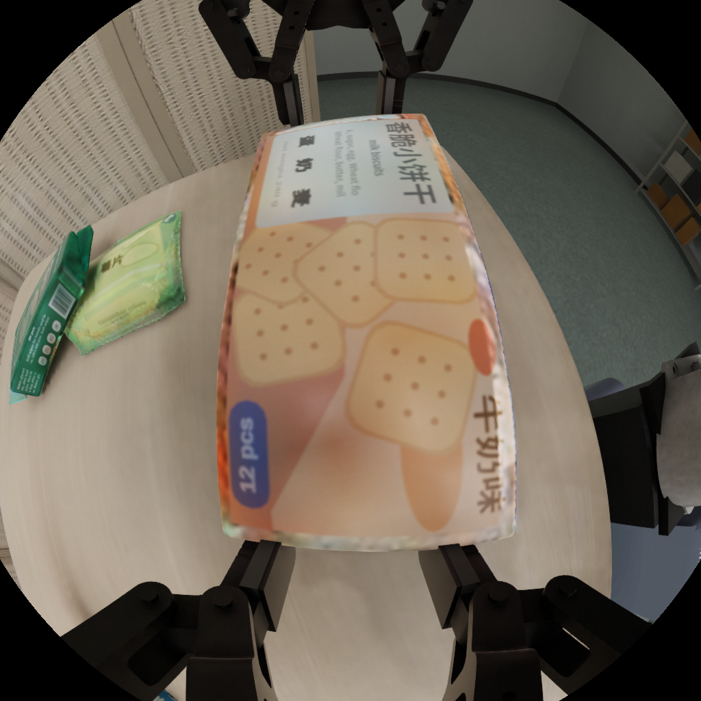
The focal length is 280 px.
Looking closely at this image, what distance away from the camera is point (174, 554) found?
0.135 meters

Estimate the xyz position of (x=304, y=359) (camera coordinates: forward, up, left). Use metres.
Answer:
(0.085, -0.003, 0.014)

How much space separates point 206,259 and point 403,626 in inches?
12.60

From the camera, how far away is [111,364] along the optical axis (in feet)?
0.598

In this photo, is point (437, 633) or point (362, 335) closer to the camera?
point (362, 335)

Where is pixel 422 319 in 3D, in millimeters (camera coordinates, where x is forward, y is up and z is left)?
(87, 10, -23)

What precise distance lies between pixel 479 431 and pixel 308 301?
0.068 m

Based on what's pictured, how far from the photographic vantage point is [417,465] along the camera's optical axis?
0.075 metres

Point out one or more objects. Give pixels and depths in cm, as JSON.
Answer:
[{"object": "dark green package", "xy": [38, 329], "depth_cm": 13.8}, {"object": "orange biscuit package", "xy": [319, 455], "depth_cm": 7.7}]

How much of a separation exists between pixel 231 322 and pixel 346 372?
0.143 ft

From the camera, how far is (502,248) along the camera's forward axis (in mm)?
215

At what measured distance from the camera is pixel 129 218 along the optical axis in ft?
0.803

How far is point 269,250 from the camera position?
98 mm

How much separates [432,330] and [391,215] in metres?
0.049

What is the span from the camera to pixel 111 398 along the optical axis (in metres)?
0.172

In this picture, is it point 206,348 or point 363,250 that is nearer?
point 363,250

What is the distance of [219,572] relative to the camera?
0.435 ft

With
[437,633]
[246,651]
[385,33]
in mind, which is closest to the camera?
[246,651]
